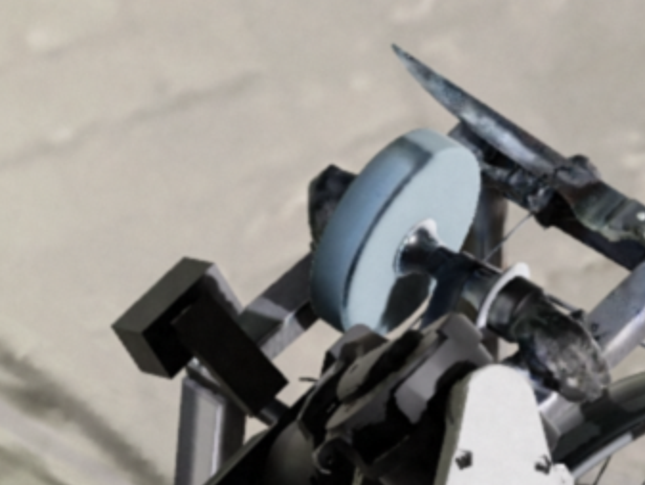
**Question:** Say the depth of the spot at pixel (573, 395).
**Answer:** Somewhere near 1.62 meters.

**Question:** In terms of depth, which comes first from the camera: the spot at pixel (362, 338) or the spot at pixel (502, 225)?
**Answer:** Looks like the spot at pixel (362, 338).

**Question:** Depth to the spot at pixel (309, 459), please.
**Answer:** 1.18 meters or so.

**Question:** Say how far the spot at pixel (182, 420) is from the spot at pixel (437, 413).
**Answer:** 0.57 meters

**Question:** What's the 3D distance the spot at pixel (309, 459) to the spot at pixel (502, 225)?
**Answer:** I'd say 0.64 meters.

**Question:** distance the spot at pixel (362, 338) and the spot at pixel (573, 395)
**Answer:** 0.47 meters or so.

